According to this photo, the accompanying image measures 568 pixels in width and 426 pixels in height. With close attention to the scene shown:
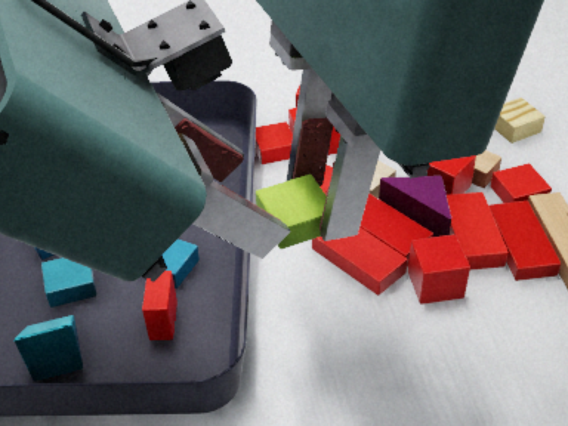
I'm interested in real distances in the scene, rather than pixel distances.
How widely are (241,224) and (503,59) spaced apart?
0.122m

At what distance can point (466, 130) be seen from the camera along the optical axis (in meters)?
0.276

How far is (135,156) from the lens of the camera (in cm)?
22.9

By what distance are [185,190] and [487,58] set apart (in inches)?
4.18

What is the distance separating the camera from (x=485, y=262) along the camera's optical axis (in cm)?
50.5

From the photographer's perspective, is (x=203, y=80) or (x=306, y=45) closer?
(x=203, y=80)

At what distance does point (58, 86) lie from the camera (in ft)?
0.714

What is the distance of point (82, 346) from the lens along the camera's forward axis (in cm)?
47.1

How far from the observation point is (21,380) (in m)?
0.454

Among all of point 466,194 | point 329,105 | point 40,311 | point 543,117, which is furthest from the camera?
point 543,117

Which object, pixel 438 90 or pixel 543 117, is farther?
pixel 543 117

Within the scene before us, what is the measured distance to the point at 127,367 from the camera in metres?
0.459

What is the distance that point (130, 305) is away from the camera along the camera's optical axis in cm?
49.3

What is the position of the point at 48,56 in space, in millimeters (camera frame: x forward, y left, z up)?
(229, 68, 45)

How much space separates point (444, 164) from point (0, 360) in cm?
31.0

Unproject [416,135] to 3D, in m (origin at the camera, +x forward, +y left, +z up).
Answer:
(0.268, -0.045, 0.026)

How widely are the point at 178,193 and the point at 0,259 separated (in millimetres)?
326
